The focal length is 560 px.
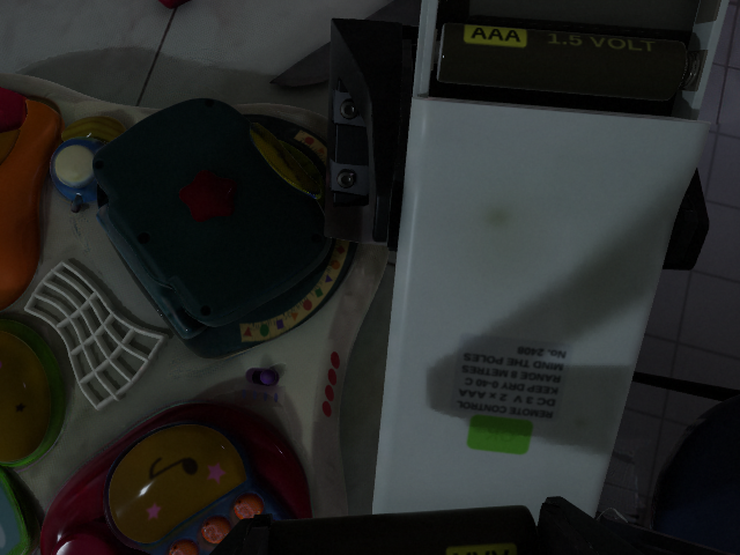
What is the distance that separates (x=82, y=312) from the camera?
0.344 meters

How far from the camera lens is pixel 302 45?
18.52 inches

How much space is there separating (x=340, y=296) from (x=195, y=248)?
98mm

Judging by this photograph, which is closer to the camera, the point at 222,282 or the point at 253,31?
the point at 222,282

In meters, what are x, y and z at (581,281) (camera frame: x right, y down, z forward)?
(0.042, 0.001, 0.112)

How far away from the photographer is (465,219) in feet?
0.361

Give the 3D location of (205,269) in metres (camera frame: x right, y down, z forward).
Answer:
(-0.088, -0.004, 0.301)

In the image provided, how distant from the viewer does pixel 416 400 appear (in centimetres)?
12.5

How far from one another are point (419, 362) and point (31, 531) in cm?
31.9

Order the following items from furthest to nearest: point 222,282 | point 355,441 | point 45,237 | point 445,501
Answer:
point 355,441
point 45,237
point 222,282
point 445,501

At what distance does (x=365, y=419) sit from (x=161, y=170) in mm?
226

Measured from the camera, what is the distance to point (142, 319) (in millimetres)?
348

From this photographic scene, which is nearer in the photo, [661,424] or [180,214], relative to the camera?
[180,214]

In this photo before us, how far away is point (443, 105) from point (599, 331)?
56mm

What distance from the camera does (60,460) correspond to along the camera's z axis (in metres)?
0.336

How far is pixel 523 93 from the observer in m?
0.111

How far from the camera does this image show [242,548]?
0.267ft
